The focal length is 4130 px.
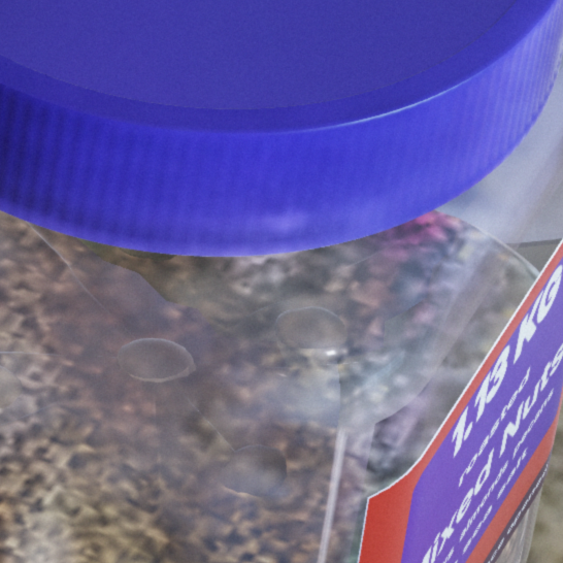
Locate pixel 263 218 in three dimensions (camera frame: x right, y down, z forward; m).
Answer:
(-0.003, -0.009, 0.590)

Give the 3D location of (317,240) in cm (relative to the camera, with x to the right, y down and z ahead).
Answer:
(0.5, -0.6, 59.5)

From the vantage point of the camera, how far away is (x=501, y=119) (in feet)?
1.985

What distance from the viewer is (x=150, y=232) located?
0.591 meters

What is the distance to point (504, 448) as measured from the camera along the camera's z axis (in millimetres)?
678

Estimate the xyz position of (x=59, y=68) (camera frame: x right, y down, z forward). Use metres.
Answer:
(-0.031, -0.030, 0.584)

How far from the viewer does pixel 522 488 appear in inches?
27.77

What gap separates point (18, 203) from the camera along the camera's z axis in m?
0.594

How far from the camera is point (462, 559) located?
2.233ft

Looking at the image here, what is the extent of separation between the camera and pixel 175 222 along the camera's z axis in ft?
1.932

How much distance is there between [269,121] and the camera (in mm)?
580

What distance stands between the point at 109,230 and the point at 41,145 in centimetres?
1.7

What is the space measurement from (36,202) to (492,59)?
0.225ft

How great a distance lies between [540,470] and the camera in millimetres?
715

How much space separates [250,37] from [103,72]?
23 millimetres
